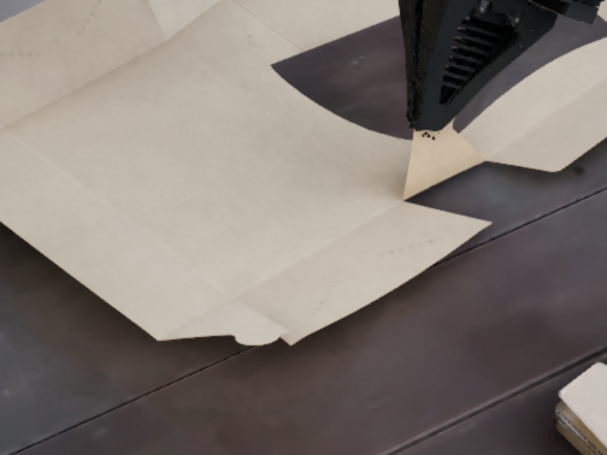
[request] Say the depth of the brown cardboard sheet @ column 275, row 202.
[reply] ~33.7 inches
[request] please estimate depth for the surface at column 218, row 325
[reply] ~30.4 inches
[request] Camera distance of the surface at column 181, row 31?
[reply] ~37.9 inches
[request] The surface at column 270, row 275 — depth?
[reply] ~32.1 inches
[request] How far is the brown cardboard sheet @ column 275, row 202 from the surface at column 218, row 325?
[reply] ~4.0 inches
[request] Report the point-to-point distance between the surface at column 181, row 31 and the surface at column 65, row 27.
[reply] ~2.5 inches
